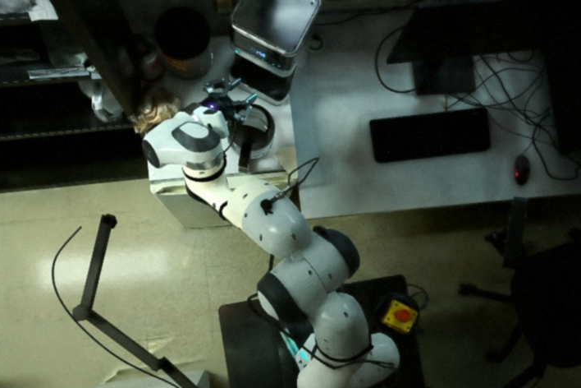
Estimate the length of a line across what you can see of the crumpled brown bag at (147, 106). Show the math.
True size ≈ 16.1 cm
Edges: (128, 118), (172, 93)
Apparent size = √((172 - 128)² + (118 - 93)²) = 51 px
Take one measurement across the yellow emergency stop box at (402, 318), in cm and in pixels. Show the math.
True size ≈ 9.7 cm
Edges: (384, 309), (412, 324)
Apparent size = √((412 - 384)² + (324 - 309)²) = 32 px
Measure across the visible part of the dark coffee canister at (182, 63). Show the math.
True size ≈ 15.0 cm
Edges: (165, 66), (212, 60)
Apparent size = √((212 - 165)² + (66 - 60)²) = 47 px
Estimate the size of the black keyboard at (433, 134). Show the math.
True size ≈ 44.9 cm
Edges: (371, 141), (488, 128)
Apparent size = √((488 - 371)² + (141 - 128)²) = 118 px
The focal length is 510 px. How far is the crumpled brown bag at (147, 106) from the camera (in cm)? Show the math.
Distance from the camera = focal length · true size / apparent size = 510 · 16.1 / 51 = 161.0 cm
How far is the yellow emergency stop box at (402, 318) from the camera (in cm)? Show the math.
Distance from the camera = focal length · true size / apparent size = 510 · 9.7 / 32 = 154.6 cm
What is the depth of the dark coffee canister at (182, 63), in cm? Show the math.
Distance from the camera = focal length · true size / apparent size = 510 · 15.0 / 47 = 162.8 cm
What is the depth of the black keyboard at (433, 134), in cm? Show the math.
Distance from the camera = focal length · true size / apparent size = 510 · 44.9 / 118 = 194.1 cm
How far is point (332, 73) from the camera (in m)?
1.864
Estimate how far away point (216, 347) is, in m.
2.396
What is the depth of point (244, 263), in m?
2.453
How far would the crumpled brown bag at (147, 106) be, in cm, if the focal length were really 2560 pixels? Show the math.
Distance from the camera = focal length · true size / apparent size = 2560 · 16.1 / 51 = 808.2 cm
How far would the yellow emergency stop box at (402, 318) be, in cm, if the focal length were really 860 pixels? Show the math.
Distance from the camera = focal length · true size / apparent size = 860 · 9.7 / 32 = 260.7 cm
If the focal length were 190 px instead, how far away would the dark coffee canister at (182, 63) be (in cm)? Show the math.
Distance from the camera = focal length · true size / apparent size = 190 · 15.0 / 47 = 60.6 cm
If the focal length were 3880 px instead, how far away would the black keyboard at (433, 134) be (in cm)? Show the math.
Distance from the camera = focal length · true size / apparent size = 3880 · 44.9 / 118 = 1476.4 cm
